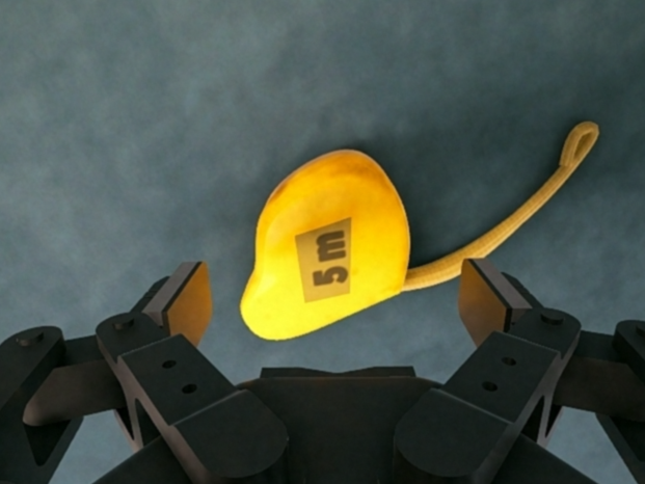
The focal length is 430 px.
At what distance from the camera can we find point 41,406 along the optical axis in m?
0.097

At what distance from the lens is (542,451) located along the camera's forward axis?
6.7cm

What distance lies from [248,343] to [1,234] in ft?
0.455

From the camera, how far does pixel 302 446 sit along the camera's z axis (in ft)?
0.225

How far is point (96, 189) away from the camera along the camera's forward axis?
0.215m

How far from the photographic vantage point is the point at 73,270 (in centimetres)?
23.0

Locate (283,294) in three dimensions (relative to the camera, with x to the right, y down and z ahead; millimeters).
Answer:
(-18, 24, 196)

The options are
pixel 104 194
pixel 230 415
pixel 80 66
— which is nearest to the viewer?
pixel 230 415

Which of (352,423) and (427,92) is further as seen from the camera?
(427,92)

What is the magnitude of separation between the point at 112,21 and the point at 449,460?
0.693ft

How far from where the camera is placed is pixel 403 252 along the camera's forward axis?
192 millimetres

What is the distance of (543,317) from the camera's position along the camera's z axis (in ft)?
0.328

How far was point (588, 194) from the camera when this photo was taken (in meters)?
0.215

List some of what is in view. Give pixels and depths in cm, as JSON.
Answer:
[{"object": "yellow tape measure", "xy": [339, 218], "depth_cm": 18.4}]

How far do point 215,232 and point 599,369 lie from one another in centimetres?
17.5

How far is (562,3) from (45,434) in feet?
0.775

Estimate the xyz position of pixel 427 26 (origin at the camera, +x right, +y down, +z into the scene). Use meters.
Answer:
(0.046, -0.094, 0.189)

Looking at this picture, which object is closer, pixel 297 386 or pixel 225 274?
pixel 297 386
